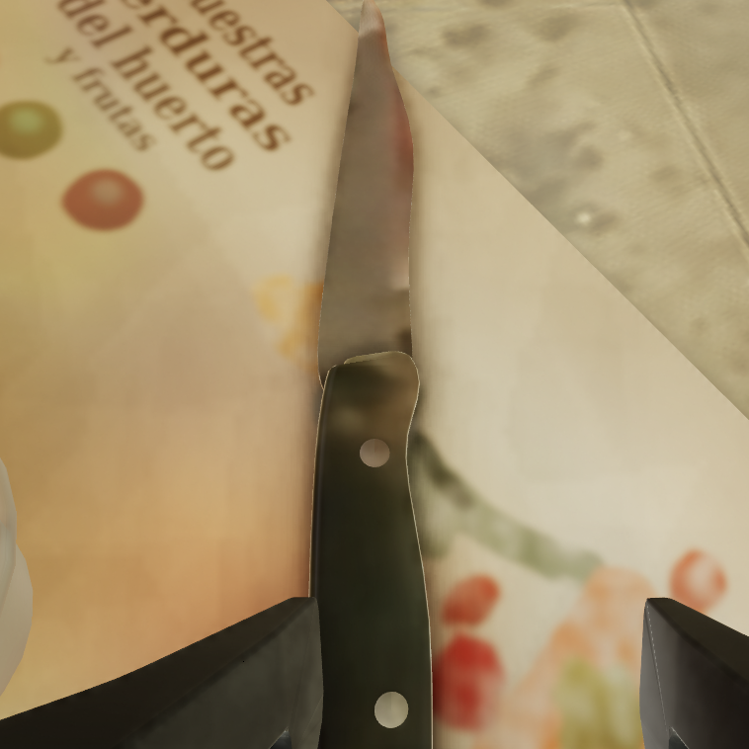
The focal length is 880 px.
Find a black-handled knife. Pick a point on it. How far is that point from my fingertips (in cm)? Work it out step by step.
Where the fingertips would meet: at (481, 650), depth ≈ 9.6 cm
Black-handled knife: at (381, 670), depth ≈ 14.4 cm
Ahead = object depth − fingertip depth = 14.4 − 9.6 = 4.8 cm
Right of the fingertips ≈ -1.7 cm
Down from the fingertips ≈ 1.9 cm
Distance = √(ahead² + right² + down²) = √(4.8² + (-1.7)² + 1.9²) = 5.4 cm
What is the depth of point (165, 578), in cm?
15.7
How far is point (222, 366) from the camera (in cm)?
17.7
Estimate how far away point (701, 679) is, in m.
0.071
